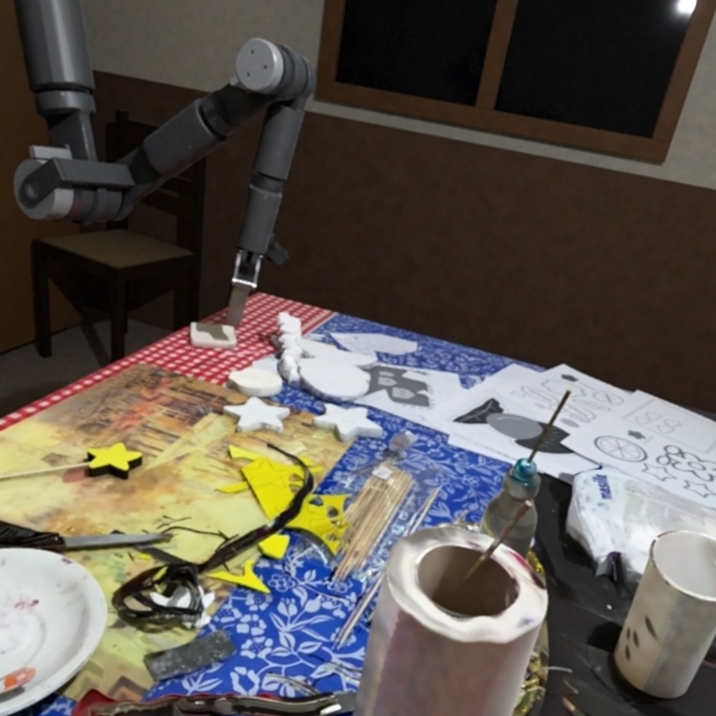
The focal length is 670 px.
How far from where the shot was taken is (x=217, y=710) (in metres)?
0.403

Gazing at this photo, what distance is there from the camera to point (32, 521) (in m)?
0.572

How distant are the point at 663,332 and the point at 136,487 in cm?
212.9

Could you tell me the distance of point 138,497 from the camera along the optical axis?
0.626 m

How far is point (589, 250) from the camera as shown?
2330 mm

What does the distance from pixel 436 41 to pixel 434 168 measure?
39.9cm

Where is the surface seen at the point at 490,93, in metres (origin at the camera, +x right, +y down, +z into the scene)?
(0.434, -0.862, 2.248)

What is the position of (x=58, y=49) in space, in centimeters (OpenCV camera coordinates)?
(-38.1, -39.0, 88.5)

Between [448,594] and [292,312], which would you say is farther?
[292,312]

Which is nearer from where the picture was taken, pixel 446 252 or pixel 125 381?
pixel 125 381

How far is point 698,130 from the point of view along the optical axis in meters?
2.119

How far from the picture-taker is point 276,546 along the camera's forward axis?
0.585 metres

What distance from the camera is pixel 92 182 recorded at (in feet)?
2.941

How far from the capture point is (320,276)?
8.833 feet

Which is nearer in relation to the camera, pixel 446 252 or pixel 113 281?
pixel 113 281

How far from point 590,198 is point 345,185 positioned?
87.6 cm

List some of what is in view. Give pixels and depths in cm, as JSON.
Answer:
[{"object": "black scissors", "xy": [55, 543], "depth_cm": 53.5}, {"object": "cup", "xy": [705, 590], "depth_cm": 51.7}, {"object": "tall white hollow cylinder", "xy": [411, 694], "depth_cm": 26.9}]

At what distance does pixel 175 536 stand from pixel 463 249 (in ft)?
6.703
